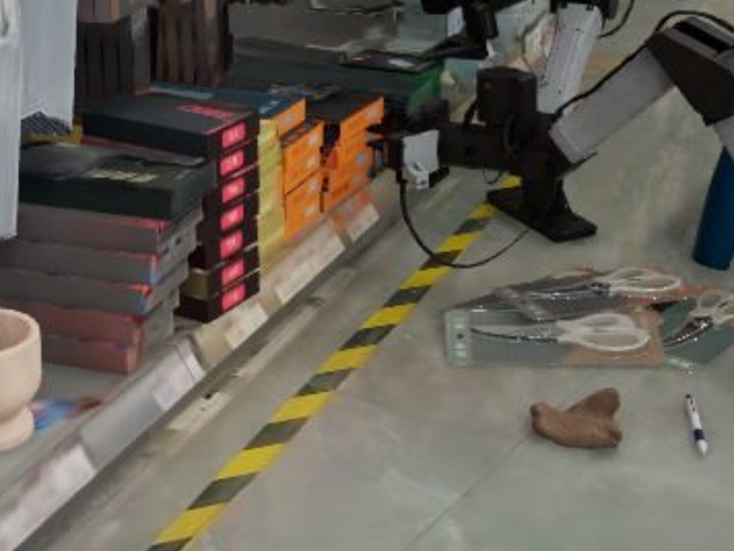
Input: depth of the flat rectangular box near column 207, row 287
[A] 8.6 feet [B] 12.2 feet [C] 4.2 feet [D] 6.0 feet
Output: D
Input: What's the camera depth reading for the point at column 695, row 506?
[A] 5.7 feet [B] 20.5 feet [C] 39.0 feet [D] 10.8 feet
Output: A
Input: Compute the depth of the point at column 613, row 267 in camera coordinates.
[A] 78.7 feet [B] 36.1 feet [C] 7.6 feet [D] 16.6 feet
Output: C
Input: Depth of the point at column 382, row 440 from the viewer?
[A] 9.7 feet [B] 6.1 feet
Output: B
Input: Taking the point at column 15, row 403 as the reference, how far behind it is the point at column 520, row 355 in depth?
[A] 0.9 feet [B] 1.6 feet [C] 2.9 feet
Output: B
Input: depth from camera for the point at column 122, row 525
[A] 11.9 feet [B] 5.5 feet
Output: B
Input: In three-dimensional space, how far apart are the point at column 382, row 440 and the flat rectangular box near column 207, row 287?
[A] 0.8 feet [B] 0.5 feet
Output: A
Input: what depth is the point at column 594, row 164 at
[A] 6.1 feet [B] 8.9 feet
Output: B
